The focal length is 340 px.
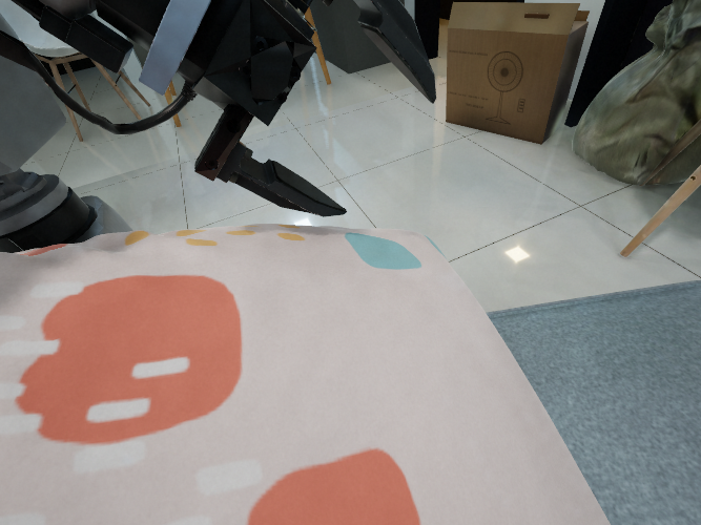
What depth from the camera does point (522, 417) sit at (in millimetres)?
170

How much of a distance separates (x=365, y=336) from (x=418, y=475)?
2.32 inches

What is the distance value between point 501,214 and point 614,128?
1.361 feet

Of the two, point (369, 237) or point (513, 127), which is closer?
point (369, 237)

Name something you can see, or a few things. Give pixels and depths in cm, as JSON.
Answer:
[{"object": "carton", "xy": [529, 89], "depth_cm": 127.4}]

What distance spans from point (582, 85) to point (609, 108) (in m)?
0.339

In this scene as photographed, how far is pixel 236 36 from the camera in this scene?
4.84 inches

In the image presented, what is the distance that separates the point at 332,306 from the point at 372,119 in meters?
1.763

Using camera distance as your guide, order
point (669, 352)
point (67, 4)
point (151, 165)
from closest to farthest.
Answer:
1. point (67, 4)
2. point (669, 352)
3. point (151, 165)

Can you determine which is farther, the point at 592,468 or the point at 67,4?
the point at 592,468

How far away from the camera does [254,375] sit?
0.428 ft

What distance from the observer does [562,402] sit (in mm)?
308

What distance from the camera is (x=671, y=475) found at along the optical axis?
0.848 feet

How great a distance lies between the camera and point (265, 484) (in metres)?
0.112

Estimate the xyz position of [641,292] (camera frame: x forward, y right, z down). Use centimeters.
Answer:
(39.3, 34.4, 3.6)

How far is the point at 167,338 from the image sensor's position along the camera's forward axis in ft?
0.434

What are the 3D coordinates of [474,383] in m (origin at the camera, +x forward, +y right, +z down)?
(0.165, 0.062, 0.061)

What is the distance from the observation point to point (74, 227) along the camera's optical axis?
1.110 ft
